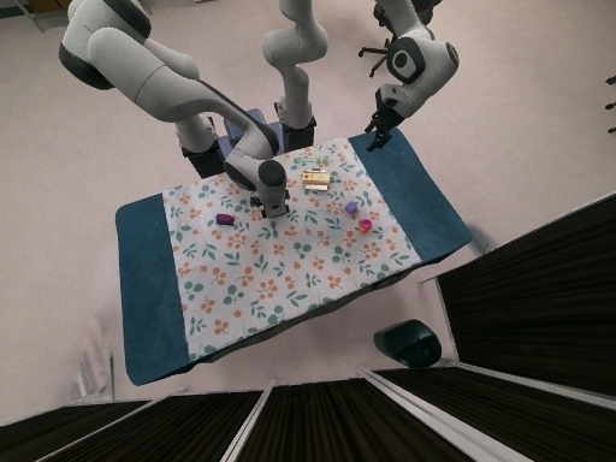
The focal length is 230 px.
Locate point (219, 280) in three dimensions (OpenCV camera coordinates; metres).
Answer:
(-0.335, 0.189, 0.874)

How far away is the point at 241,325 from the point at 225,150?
3.867ft

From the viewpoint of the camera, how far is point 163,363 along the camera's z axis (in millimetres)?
765

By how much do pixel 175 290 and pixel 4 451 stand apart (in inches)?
25.00

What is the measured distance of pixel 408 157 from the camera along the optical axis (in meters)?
1.137

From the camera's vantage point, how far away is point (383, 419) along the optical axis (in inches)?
26.03

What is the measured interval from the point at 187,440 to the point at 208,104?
92.4 centimetres

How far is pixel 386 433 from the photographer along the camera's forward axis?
0.570 meters

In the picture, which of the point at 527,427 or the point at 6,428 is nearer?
the point at 527,427

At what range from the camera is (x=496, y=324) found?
984 mm

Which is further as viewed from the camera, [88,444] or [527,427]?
[88,444]

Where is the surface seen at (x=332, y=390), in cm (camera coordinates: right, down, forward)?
(11.0, 70.9, 102.6)

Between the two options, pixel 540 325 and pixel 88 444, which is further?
pixel 540 325

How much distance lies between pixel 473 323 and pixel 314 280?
2.782ft

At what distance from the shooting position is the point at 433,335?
46.73 inches

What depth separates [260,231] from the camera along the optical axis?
37.67 inches

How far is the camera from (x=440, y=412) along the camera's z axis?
0.581 m
